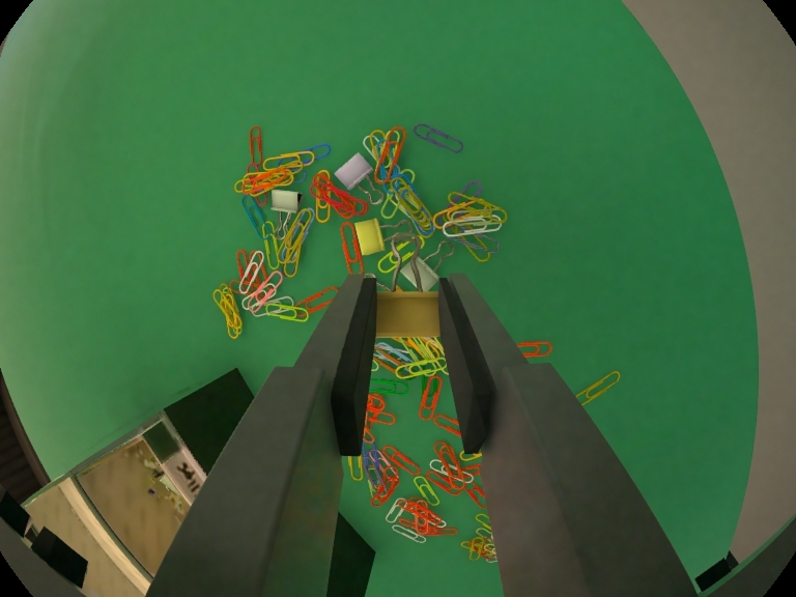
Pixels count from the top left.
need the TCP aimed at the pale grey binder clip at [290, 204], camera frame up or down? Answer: Up.
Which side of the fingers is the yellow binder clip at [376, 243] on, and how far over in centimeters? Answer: Just about 1.3 cm left.
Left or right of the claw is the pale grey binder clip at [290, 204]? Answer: Left for the pale grey binder clip at [290, 204].
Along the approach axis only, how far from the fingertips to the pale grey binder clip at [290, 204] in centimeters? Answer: The pale grey binder clip at [290, 204] is 9.5 cm ahead.
